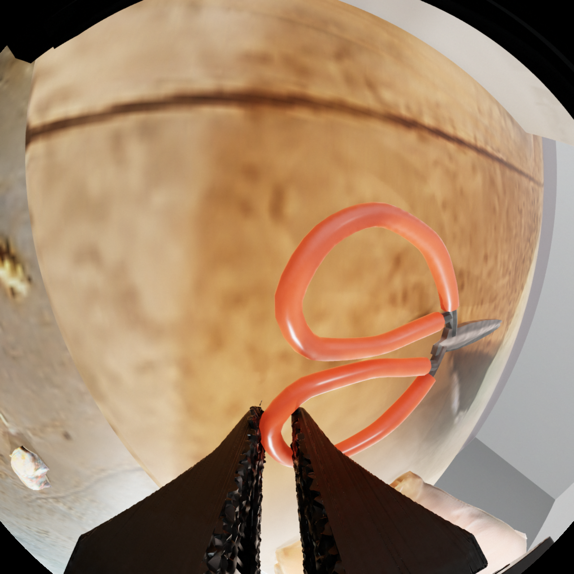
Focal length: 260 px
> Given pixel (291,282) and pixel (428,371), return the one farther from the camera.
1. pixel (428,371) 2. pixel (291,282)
1. pixel (428,371)
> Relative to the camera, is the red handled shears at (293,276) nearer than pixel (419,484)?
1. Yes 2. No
1. Yes
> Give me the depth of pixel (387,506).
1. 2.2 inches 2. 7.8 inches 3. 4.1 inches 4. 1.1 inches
4. 1.1 inches
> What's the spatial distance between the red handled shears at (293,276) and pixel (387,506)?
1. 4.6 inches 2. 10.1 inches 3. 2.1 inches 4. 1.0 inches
3. 2.1 inches
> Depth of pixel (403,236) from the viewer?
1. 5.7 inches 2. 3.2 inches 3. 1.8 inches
2. 3.2 inches
